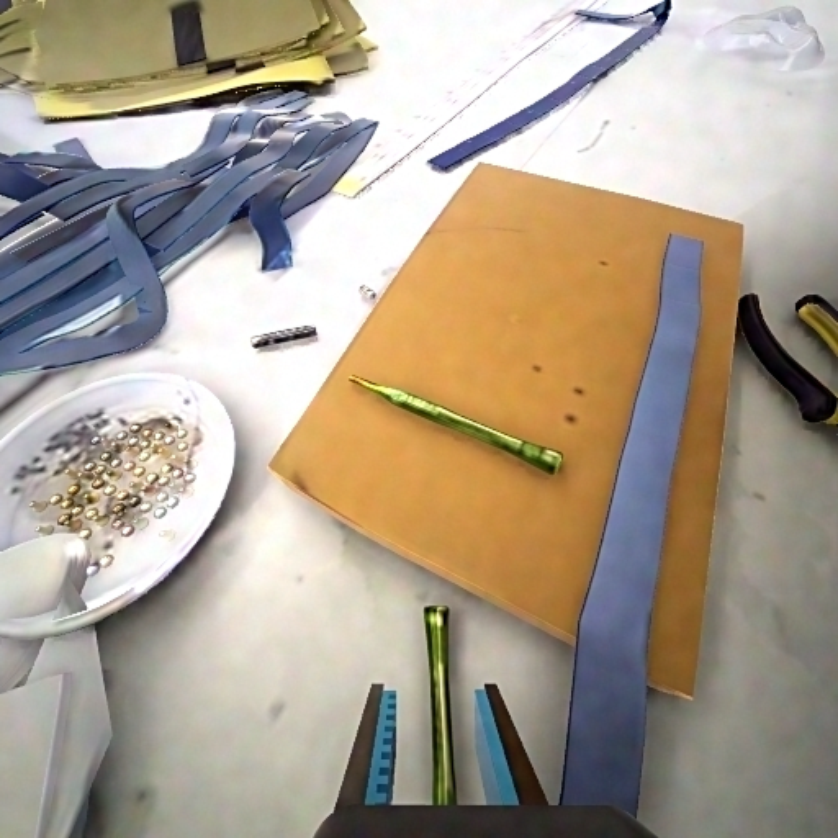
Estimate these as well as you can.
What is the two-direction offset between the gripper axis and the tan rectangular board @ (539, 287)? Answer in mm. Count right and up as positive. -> 65, 174
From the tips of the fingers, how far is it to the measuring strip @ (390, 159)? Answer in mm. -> 381
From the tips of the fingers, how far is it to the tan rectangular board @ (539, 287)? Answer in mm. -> 203
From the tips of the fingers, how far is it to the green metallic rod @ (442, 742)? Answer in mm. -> 26
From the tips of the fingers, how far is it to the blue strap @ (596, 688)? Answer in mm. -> 52
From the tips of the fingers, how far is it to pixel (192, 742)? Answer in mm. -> 90
